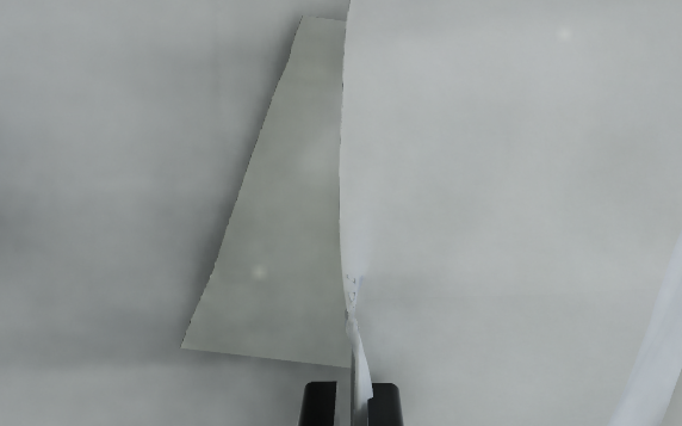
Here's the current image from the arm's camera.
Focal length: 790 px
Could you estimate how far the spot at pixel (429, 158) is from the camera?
0.145 m, roughly.
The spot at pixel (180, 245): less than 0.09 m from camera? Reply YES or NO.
NO
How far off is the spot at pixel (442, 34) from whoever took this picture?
Roughly 0.138 m.
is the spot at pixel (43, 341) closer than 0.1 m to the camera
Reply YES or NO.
NO
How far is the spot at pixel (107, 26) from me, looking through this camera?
The depth is 0.167 m.
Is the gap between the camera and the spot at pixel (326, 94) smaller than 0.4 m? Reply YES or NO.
YES
